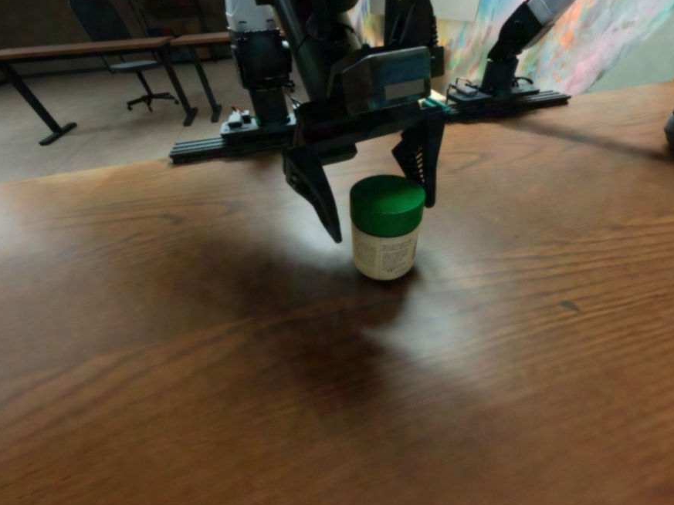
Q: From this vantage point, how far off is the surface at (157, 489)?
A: About 163 millimetres from the camera.
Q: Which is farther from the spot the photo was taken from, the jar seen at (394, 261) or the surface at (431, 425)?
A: the jar seen at (394, 261)
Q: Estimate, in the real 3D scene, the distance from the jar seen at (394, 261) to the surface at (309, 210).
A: Around 171 millimetres, point to point.
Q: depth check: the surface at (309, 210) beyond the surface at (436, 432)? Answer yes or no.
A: Yes.
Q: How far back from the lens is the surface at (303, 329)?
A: 230 millimetres, roughly.
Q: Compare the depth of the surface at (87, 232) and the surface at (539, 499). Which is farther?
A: I'd go with the surface at (87, 232).
